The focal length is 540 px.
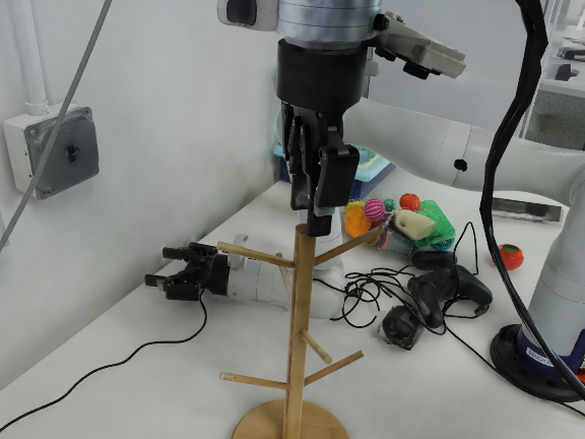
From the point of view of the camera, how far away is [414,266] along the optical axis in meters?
1.080

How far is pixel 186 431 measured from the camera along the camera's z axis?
29.12 inches

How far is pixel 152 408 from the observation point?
770 mm

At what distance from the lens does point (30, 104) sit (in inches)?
27.08

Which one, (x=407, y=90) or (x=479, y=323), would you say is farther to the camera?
(x=407, y=90)

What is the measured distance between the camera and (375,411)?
79.0 centimetres

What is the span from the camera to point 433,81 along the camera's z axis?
1623 mm

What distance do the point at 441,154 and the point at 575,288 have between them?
26.3 centimetres

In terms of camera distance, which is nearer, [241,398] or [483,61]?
[241,398]

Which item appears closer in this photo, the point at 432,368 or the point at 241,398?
the point at 241,398

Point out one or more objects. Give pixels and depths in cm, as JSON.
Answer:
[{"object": "wooden mug tree", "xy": [291, 409], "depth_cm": 66.3}, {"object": "black rectangular slab", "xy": [507, 211], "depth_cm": 129.3}]

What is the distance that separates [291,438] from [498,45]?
125.1cm

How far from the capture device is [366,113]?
0.813 m

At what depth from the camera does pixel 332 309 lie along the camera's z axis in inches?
36.63

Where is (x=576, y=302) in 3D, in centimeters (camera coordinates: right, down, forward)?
(39.7, 11.6, 77.2)

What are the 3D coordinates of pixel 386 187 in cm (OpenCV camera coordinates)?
(24.2, -8.3, 141.2)

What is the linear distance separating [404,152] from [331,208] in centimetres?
33.2

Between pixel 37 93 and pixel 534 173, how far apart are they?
67.6 cm
